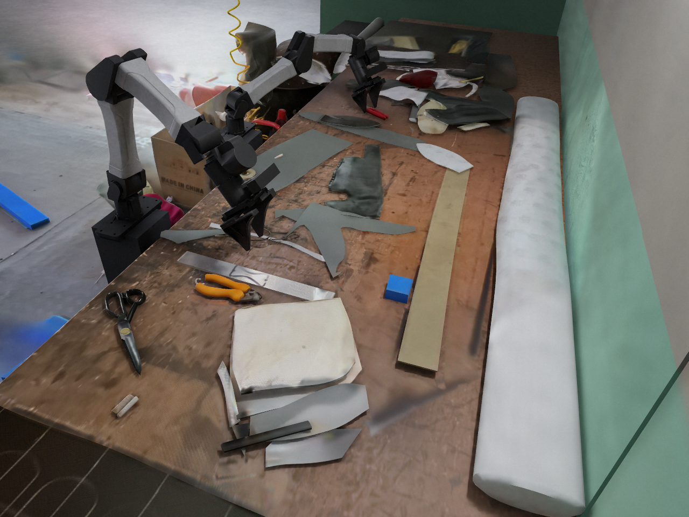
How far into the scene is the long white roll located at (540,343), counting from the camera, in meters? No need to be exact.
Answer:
approx. 0.98 m
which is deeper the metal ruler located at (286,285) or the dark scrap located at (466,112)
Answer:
the dark scrap
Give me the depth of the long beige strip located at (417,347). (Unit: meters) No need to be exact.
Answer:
approx. 1.03 m
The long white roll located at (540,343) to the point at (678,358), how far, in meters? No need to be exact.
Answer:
approx. 0.41 m
